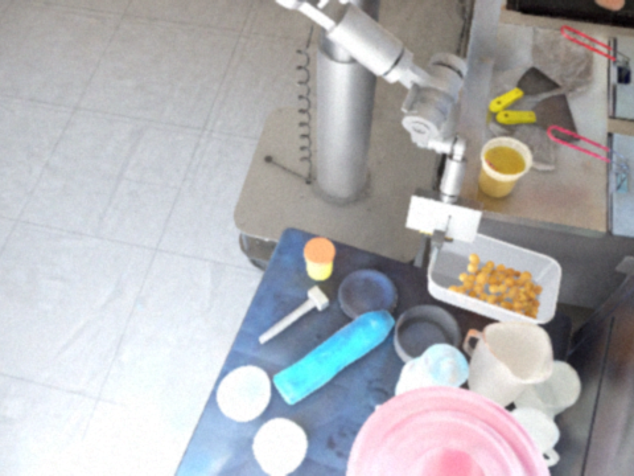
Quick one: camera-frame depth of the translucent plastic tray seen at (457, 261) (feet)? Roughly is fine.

The estimated depth of the translucent plastic tray seen at (457, 261) from the camera is 5 ft.

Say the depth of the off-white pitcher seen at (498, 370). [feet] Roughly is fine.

As far as I can tell, the off-white pitcher seen at (498, 370) is 4 ft from the camera.

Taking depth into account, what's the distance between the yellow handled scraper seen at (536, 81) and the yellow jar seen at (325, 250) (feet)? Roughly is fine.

In the real scene, the yellow handled scraper seen at (536, 81) and the yellow jar seen at (325, 250) are separated by 2 ft, point to point.

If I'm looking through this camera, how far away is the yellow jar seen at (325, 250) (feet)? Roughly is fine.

Along the camera's viewing axis, the yellow jar seen at (325, 250) is 5 ft out.

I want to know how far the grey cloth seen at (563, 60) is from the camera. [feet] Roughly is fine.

The grey cloth seen at (563, 60) appears at a camera distance of 6 ft.

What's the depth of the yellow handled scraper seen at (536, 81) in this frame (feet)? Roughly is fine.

From the viewpoint of this photo, the yellow handled scraper seen at (536, 81) is 6 ft away.

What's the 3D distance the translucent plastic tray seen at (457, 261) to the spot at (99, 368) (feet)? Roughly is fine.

The translucent plastic tray seen at (457, 261) and the spot at (99, 368) are 4 ft apart.

